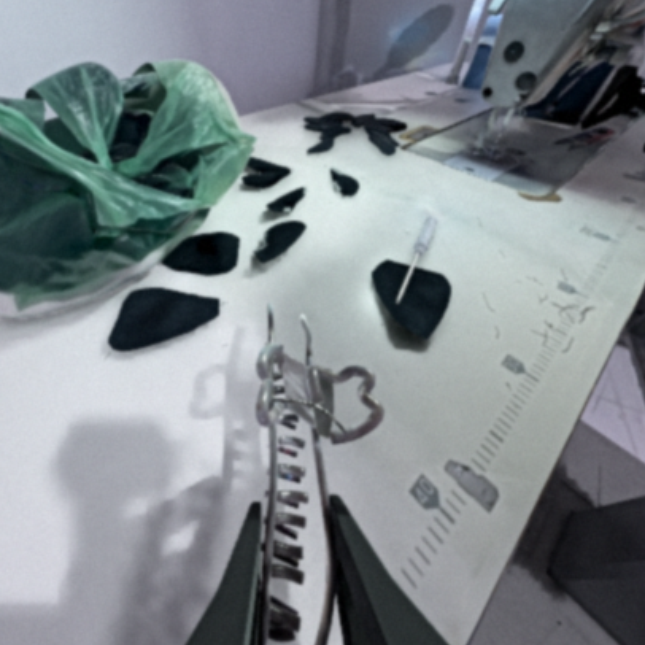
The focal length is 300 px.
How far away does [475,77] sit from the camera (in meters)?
0.597

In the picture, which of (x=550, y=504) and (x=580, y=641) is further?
(x=550, y=504)

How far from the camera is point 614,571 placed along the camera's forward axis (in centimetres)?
54.2

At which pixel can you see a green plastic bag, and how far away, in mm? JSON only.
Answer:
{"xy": [24, 196], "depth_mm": 141}

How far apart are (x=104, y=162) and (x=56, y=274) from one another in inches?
3.44

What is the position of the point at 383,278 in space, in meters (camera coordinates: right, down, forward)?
(0.039, -0.045, 0.241)

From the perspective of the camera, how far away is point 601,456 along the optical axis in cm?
76.6

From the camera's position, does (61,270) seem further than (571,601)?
No

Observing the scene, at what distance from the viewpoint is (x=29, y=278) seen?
0.164m

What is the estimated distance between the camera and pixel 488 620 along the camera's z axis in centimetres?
59.9

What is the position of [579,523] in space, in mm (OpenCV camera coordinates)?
(380, 279, 660)

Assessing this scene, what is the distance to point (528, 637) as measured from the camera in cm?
60.0

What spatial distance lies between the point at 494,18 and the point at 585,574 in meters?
0.918

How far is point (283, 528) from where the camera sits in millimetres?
121

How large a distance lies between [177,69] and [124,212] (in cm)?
16.9

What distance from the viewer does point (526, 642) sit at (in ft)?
1.959

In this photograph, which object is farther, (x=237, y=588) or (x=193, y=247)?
(x=193, y=247)

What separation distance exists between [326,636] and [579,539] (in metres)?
0.675
